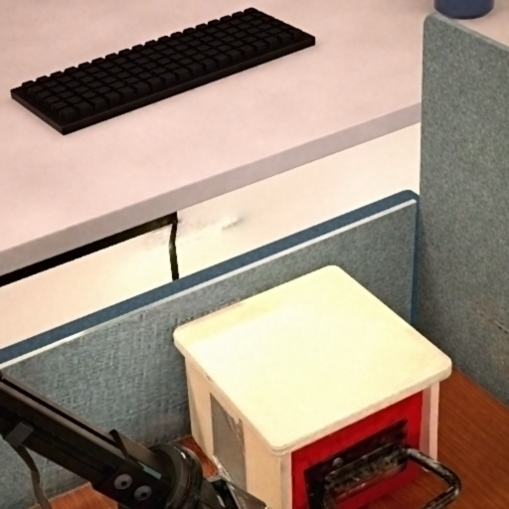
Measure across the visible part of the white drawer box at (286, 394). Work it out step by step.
Physical size ≈ 20.3 cm
Edge pixels: (190, 427), (434, 345)
Size in pixels = √((434 − 190)² + (427 − 345)²) = 257 px
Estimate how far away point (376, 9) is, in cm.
157.2
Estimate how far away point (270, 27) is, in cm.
149.3
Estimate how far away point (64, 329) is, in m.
1.11
